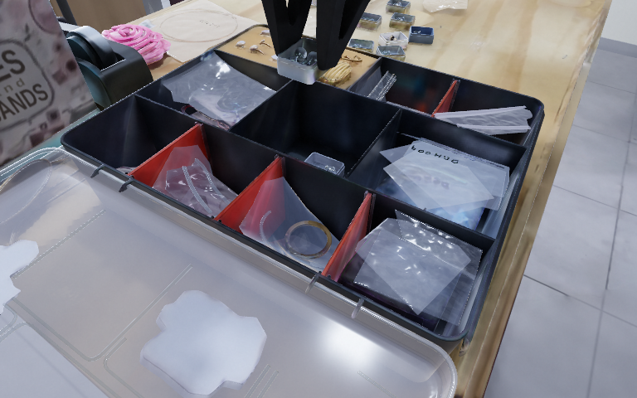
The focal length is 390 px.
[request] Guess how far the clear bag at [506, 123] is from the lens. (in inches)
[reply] roughly 9.1 inches
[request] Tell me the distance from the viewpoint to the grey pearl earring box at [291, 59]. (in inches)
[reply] roughly 7.6 inches
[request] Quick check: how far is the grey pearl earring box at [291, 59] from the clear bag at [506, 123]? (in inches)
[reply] roughly 5.2 inches
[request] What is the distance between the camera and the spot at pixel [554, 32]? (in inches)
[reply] roughly 17.1 inches
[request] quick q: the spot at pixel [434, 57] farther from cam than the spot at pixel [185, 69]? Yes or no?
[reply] yes
